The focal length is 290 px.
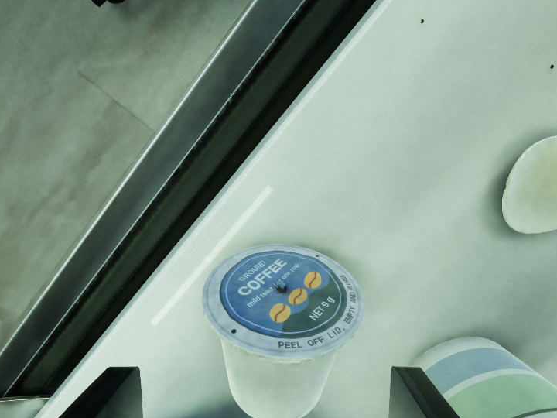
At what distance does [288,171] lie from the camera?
107 mm

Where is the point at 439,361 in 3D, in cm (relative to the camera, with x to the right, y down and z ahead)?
(7.2, 6.9, 12.7)

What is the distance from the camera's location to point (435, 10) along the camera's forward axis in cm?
9.7

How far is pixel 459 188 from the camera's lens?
114mm

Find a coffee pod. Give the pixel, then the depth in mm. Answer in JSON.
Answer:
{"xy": [299, 289], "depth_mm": 91}

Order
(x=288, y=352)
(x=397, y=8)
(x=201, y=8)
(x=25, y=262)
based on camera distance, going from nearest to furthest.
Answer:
(x=288, y=352), (x=397, y=8), (x=201, y=8), (x=25, y=262)

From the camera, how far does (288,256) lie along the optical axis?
0.105 m

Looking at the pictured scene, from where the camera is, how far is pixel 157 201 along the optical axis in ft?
0.544

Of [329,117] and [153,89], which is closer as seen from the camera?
[329,117]

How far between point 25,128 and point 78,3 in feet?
1.278

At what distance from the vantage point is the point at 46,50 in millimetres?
826

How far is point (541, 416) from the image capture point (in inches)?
3.64

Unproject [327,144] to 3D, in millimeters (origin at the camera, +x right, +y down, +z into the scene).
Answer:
(18, -23, 105)

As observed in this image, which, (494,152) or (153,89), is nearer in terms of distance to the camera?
(494,152)

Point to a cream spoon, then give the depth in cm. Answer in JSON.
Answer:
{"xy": [551, 173], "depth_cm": 11.3}

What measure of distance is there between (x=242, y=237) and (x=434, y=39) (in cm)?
9.6

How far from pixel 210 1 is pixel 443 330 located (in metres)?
0.978

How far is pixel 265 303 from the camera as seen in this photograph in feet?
0.276

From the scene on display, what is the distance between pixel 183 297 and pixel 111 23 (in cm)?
99.0
